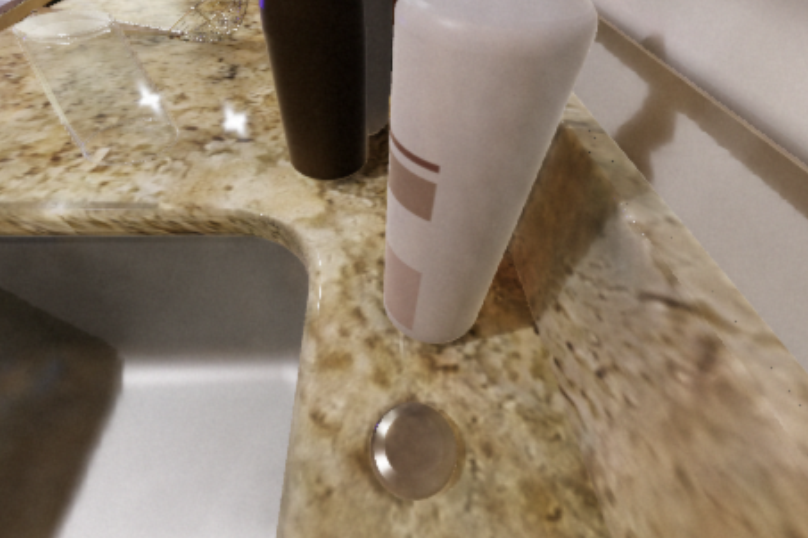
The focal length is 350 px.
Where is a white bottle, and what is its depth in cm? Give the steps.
Location: (468, 173)
Endpoints: (390, 119), (557, 126)
Apparent span = √((557 − 390)² + (126 − 119)²) = 167 px
Real span ≈ 5.5 cm
Depth = focal length × real span / apparent span = 350 × 5.5 / 167 = 11.5 cm
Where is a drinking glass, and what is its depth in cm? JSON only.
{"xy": [77, 56], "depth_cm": 25.4}
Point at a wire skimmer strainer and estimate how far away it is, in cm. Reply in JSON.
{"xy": [143, 29], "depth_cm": 49.7}
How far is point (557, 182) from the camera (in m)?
0.196
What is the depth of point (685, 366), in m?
0.117
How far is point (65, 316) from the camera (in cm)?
37.8
